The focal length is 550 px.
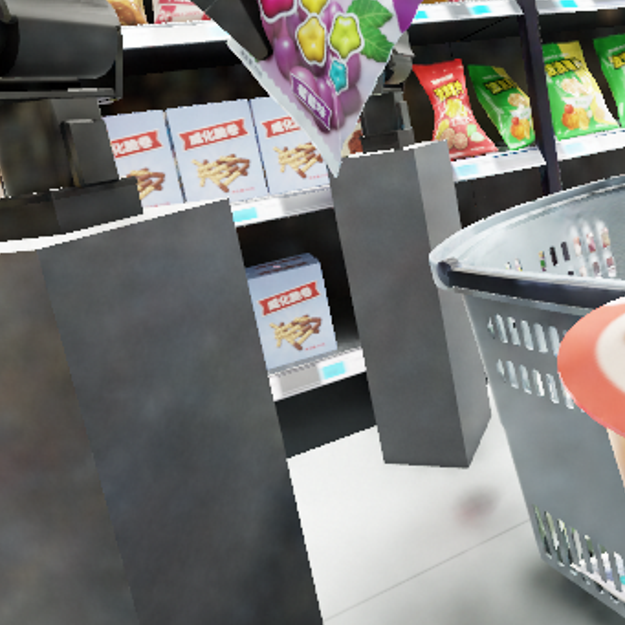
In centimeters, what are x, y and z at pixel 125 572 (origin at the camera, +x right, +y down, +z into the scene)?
(-9.2, 13.5, 38.0)

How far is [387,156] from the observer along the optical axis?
0.73 m

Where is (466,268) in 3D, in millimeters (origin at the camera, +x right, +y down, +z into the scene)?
(134, -38, 465)

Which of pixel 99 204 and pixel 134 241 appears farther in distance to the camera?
pixel 99 204

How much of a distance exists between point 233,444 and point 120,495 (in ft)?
0.29

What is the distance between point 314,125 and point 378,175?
496 millimetres

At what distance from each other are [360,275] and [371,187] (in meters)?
0.14

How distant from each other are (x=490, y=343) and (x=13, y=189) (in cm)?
38.3

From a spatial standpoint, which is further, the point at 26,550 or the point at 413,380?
the point at 413,380

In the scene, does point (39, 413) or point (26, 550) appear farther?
point (26, 550)

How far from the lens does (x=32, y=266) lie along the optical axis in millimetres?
331

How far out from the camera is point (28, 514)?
40.9cm

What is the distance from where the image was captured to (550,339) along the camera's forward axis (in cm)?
43.2

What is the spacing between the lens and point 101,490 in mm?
365

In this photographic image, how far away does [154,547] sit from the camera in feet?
1.29

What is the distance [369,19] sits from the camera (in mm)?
207

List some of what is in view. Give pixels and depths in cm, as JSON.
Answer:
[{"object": "purple candy packet", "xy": [321, 4], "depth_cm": 22.9}]

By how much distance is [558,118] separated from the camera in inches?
37.66
